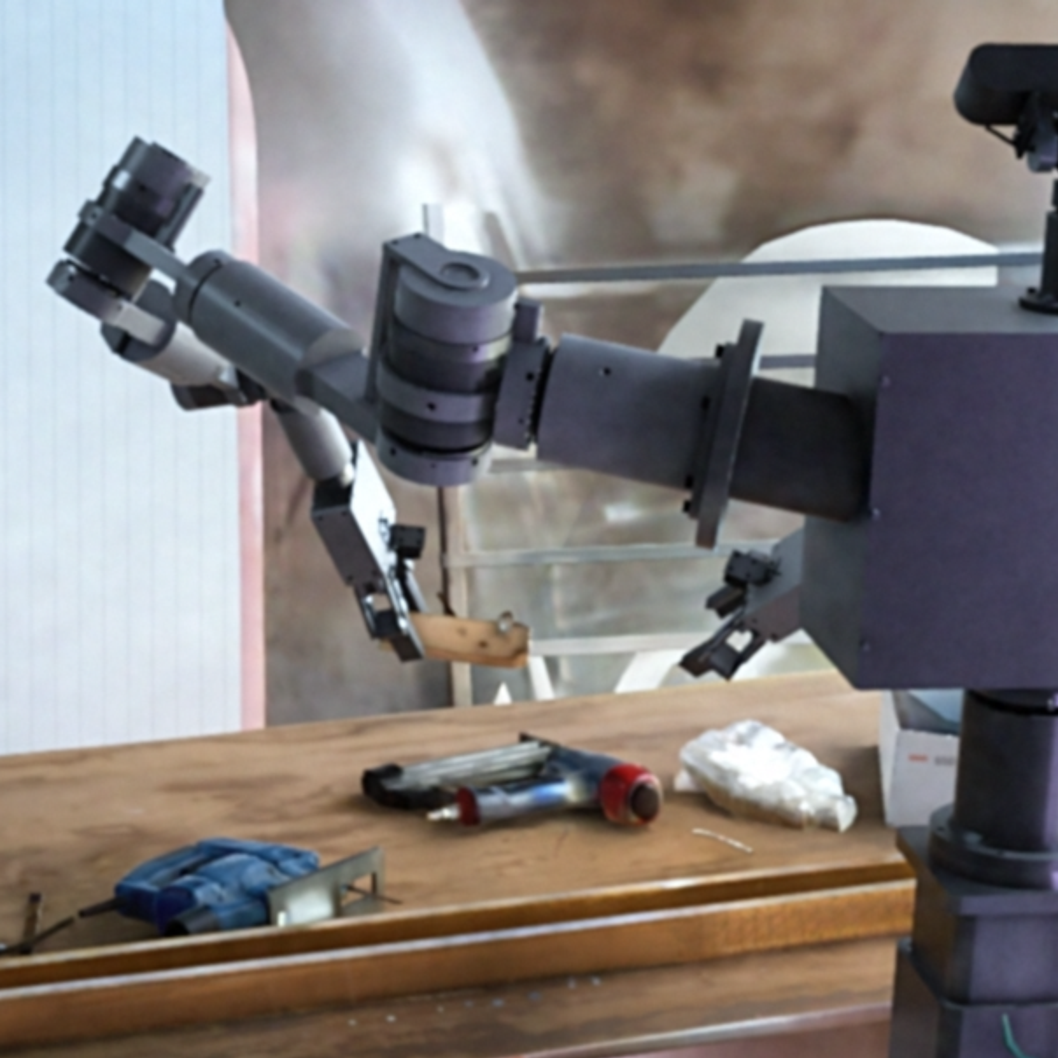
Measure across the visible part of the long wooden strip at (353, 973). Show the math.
Actual size ≈ 4.7 cm
Endpoints: (351, 949), (357, 1003)
Size in pixels = √((357 − 351)² + (1003 − 949)²) = 54 px
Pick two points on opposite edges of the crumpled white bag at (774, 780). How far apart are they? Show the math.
Actual size ≈ 18.4 cm
Endpoints: (687, 744), (855, 814)
Size in pixels = √((855 − 687)² + (814 − 744)²) = 182 px
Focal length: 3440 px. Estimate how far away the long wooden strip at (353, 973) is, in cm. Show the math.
Distance = focal length × actual size / size in pixels = 3440 × 4.7 / 54 = 299.4 cm
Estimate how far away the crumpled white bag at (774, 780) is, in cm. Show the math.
Distance = focal length × actual size / size in pixels = 3440 × 18.4 / 182 = 347.8 cm
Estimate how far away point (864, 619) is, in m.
2.410
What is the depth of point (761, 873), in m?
3.090
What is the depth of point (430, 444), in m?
2.455
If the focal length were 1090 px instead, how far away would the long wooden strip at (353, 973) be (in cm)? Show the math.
Distance = focal length × actual size / size in pixels = 1090 × 4.7 / 54 = 94.9 cm
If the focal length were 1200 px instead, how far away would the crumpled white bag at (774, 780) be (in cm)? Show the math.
Distance = focal length × actual size / size in pixels = 1200 × 18.4 / 182 = 121.3 cm
